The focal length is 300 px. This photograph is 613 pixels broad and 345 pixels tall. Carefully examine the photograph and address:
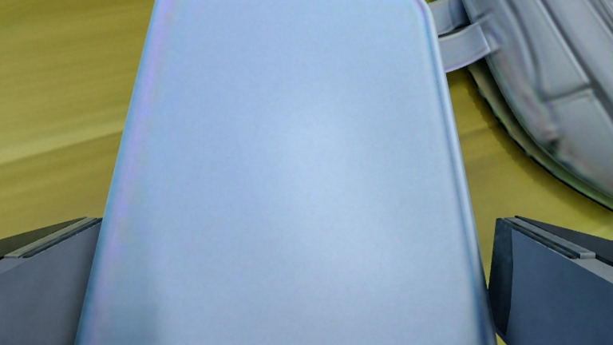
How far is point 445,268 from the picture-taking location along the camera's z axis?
72mm

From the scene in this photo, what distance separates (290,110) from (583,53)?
6.69 inches

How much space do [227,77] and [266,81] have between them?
1.1 centimetres

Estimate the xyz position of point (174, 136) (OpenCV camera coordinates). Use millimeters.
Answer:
(-34, -9, 77)

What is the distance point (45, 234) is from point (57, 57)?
0.536ft

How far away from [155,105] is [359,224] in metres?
0.06

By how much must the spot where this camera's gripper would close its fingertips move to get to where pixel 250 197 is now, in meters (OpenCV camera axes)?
(-0.012, -0.015, -0.020)

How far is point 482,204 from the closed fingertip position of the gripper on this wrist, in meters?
0.12

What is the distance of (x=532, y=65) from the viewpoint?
0.16 m

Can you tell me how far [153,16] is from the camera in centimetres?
9.0

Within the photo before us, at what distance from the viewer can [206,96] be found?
0.08 m

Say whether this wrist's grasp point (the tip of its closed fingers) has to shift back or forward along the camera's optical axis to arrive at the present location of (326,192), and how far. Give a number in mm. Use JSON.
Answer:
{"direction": "back", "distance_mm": 17}

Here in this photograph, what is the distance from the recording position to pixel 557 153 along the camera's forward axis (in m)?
0.16

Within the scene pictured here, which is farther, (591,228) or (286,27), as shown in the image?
(591,228)

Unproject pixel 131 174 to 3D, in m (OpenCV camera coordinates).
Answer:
(-0.042, 0.000, 0.073)

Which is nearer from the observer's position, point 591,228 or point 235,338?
point 235,338

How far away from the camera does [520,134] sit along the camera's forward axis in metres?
0.18

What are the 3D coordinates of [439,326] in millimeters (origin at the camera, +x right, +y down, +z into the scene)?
(30, 35, 68)

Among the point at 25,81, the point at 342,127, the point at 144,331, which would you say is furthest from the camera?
the point at 25,81

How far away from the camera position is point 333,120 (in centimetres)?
8.3

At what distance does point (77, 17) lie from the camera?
0.18 m

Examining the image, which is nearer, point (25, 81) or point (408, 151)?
point (408, 151)

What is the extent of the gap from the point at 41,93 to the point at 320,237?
7.30 inches

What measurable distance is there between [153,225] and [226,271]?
20mm

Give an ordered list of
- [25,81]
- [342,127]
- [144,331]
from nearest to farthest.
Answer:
1. [144,331]
2. [342,127]
3. [25,81]

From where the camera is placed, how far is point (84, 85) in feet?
0.56

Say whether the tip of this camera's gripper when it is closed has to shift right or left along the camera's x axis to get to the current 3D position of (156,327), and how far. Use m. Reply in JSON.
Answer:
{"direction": "left", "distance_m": 0.030}
